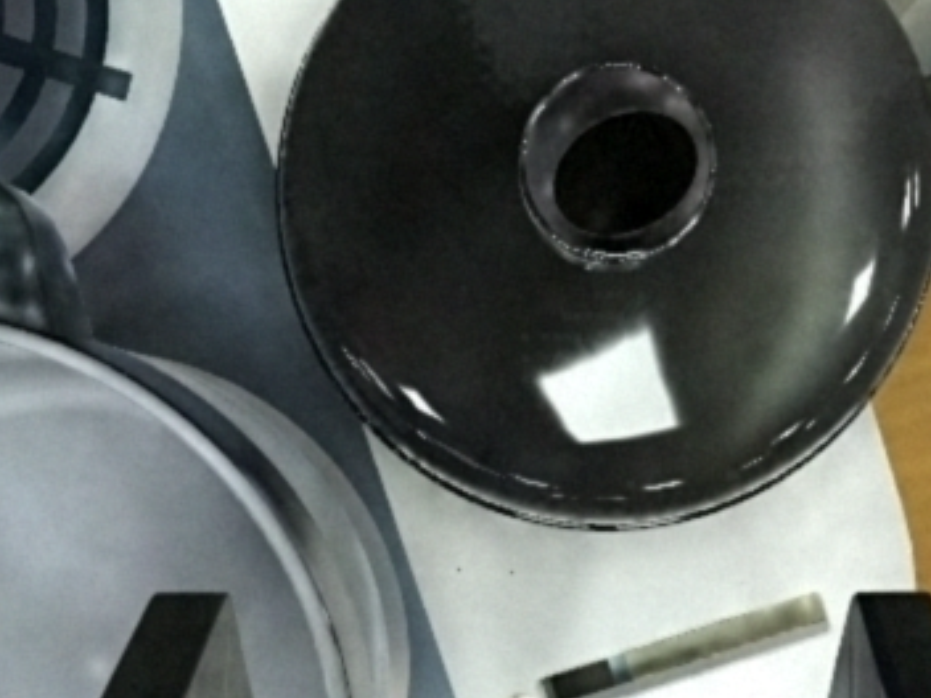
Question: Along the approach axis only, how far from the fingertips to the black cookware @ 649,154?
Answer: approximately 0.082 m

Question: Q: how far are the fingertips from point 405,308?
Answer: approximately 0.090 m

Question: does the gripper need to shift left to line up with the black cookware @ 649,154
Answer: no

